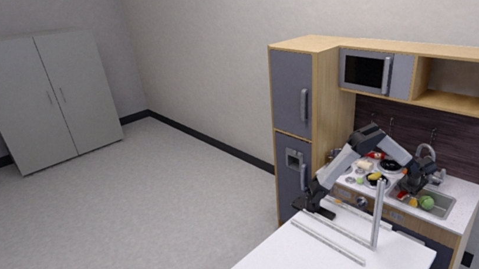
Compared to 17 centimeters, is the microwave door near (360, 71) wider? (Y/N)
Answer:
Y
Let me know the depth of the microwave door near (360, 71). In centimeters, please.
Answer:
Roughly 140 centimeters
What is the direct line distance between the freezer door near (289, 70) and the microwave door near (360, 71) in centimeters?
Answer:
Roughly 33 centimeters
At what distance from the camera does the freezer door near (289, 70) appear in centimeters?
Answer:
Roughly 146 centimeters
